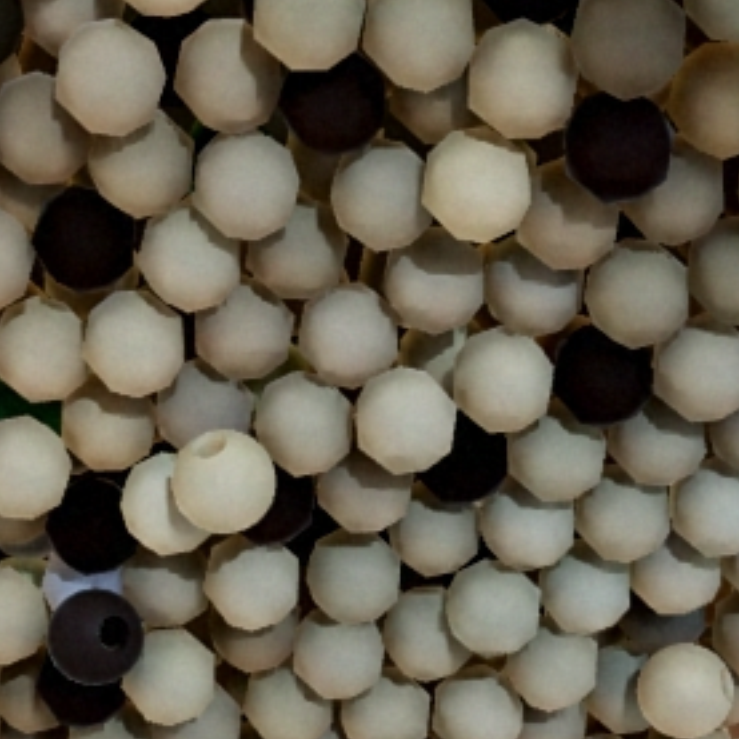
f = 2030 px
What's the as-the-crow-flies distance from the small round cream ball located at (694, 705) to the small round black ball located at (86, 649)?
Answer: 0.034 m
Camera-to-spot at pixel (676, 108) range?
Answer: 0.099 m
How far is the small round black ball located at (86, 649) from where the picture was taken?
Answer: 0.111 m
